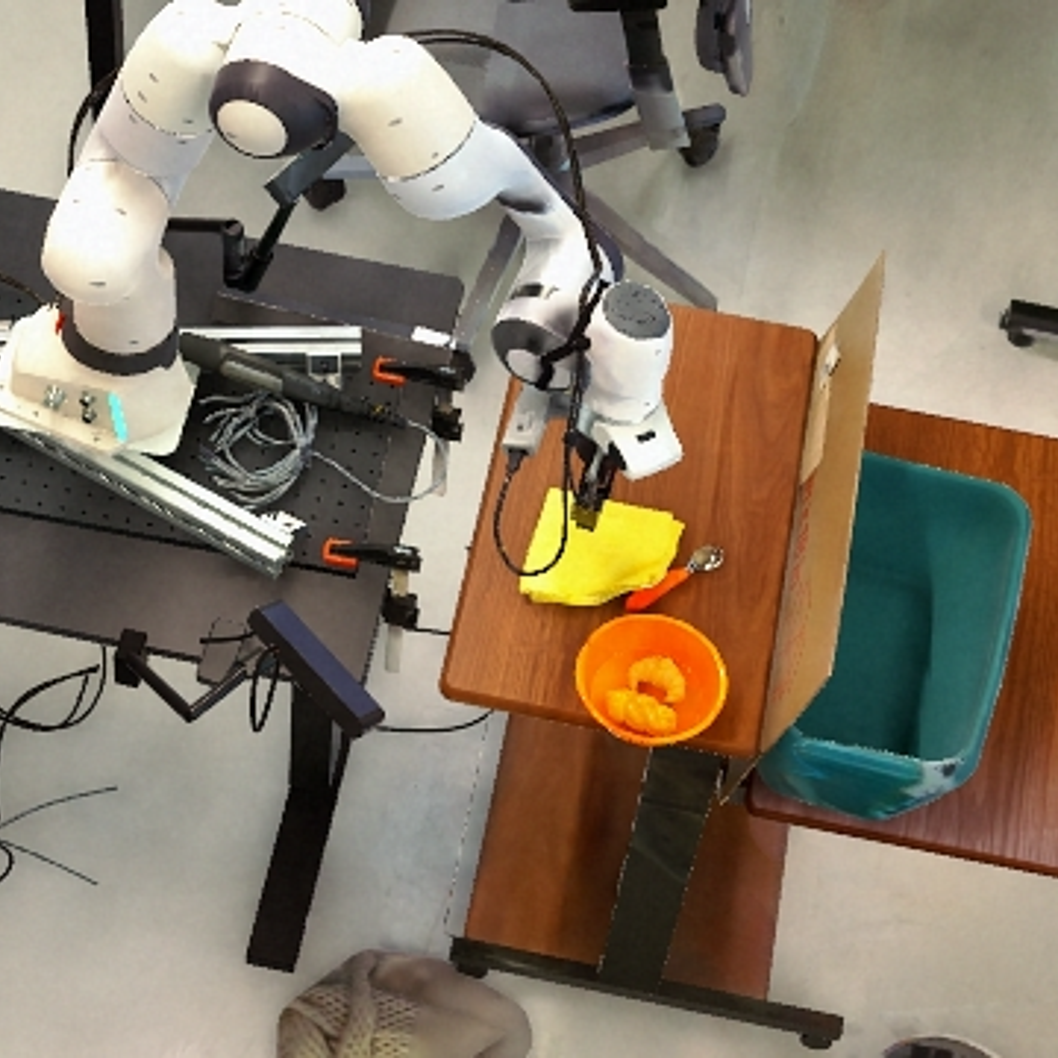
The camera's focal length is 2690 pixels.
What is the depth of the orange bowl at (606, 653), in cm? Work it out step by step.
Actual span ~ 16.0 cm
Edges: (576, 680), (725, 680)
Span in pixels = 725 - 576 = 149 px
Distance from the camera = focal length * actual span / span in pixels = 2690 * 16.0 / 149 = 288.9 cm
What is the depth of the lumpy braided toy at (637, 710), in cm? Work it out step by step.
Actual span ~ 8.0 cm
Edges: (605, 698), (675, 724)
Span in pixels = sqrt((675 - 605)**2 + (724 - 698)**2) = 75 px
Distance from the camera = focal length * actual span / span in pixels = 2690 * 8.0 / 75 = 286.9 cm
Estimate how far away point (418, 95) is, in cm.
249.8
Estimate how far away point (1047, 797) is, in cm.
299.3
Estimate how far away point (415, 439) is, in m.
3.124
